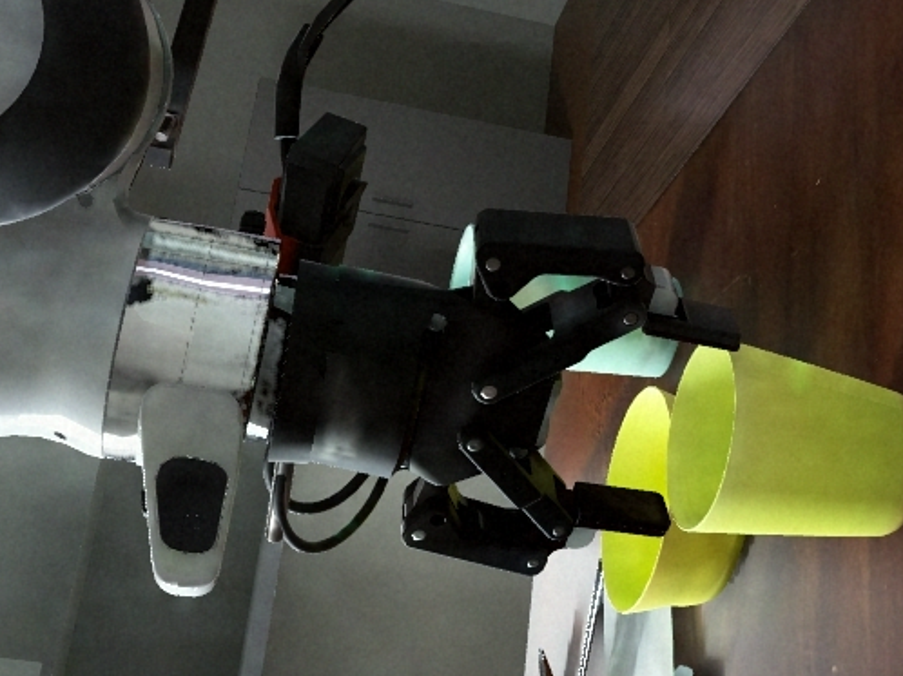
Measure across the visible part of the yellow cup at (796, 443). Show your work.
Real size ≈ 6.6 cm
Edges: (794, 534), (798, 361)
Size in the image = √((798 − 794)² + (534 − 361)²) = 173 px
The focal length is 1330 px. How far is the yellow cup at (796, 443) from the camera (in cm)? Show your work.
Depth = focal length × real size ÷ size in the image = 1330 × 6.6 ÷ 173 = 50.7 cm
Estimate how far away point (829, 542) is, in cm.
58.4
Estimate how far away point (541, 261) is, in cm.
46.2
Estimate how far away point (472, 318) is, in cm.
47.5
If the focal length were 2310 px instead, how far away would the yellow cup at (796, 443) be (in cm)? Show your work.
Depth = focal length × real size ÷ size in the image = 2310 × 6.6 ÷ 173 = 88.1 cm
